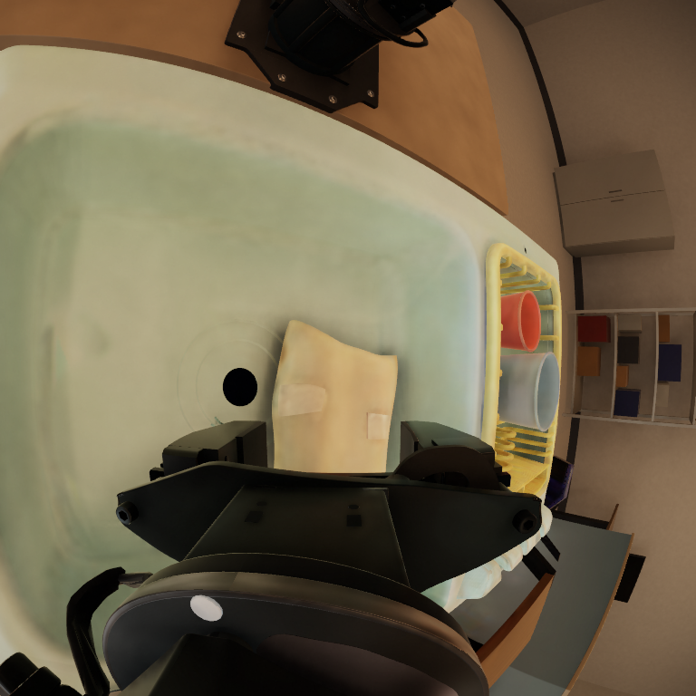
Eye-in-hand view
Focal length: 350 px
Prompt: Need to know if the beige rectangular packet at <323, 384> is further from the camera than the yellow dish rack at <535, 475>.
Response: no

Prompt: Need to know if the point at <229, 456> is further from the camera than the point at <492, 391>.
Response: no

Prompt: Need to know if the point at <10, 396> is further from the camera than the point at <314, 24>.
Response: no

Prompt: Need to know if the point at <296, 82> is further from the camera than the point at <287, 304>.
Response: yes

Prompt: Give the depth of the point at <215, 231> relative to the camera.
Response: Its depth is about 14.3 cm.

Prompt: Measure how far the beige rectangular packet at <323, 384> and the yellow dish rack at <535, 475> are from each other.
Response: The distance is about 19.0 cm.

Prompt: The point at <287, 304> is how far from the point at <229, 456>?
Response: approx 9.5 cm

